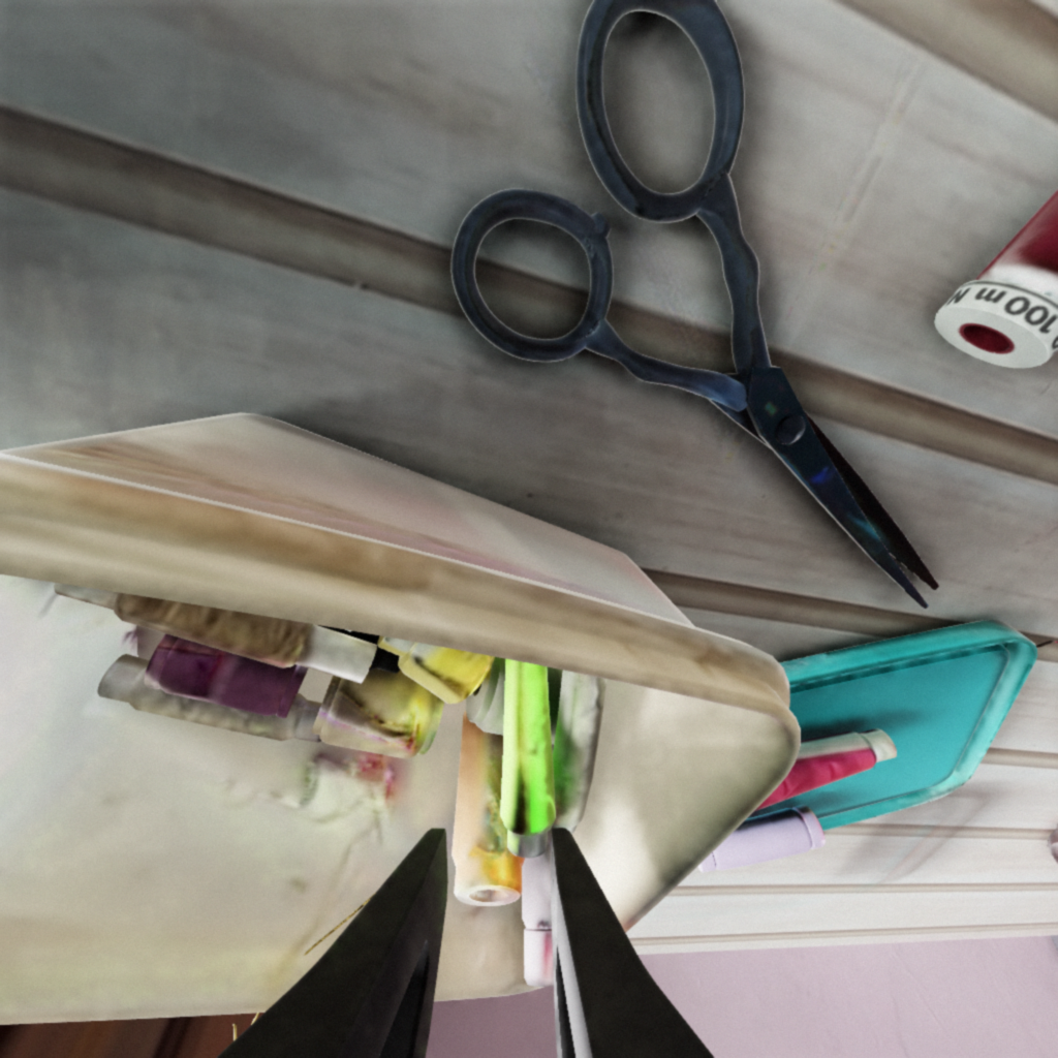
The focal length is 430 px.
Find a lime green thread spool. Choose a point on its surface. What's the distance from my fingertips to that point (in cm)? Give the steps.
Where the fingertips would meet: pixel (499, 856), depth ≈ 7.9 cm
Lime green thread spool: pixel (527, 759), depth ≈ 8.6 cm
Forward = object depth - fingertip depth = 8.6 - 7.9 = 0.7 cm
Right of the fingertips ≈ 0.5 cm
Down from the fingertips ≈ -1.4 cm
Straight-line distance = sqrt(forward^2 + right^2 + down^2) = sqrt(0.7^2 + 0.5^2 + (-1.4)^2) = 1.6 cm
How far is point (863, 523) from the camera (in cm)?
10.4
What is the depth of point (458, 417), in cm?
8.9
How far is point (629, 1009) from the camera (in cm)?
4.0
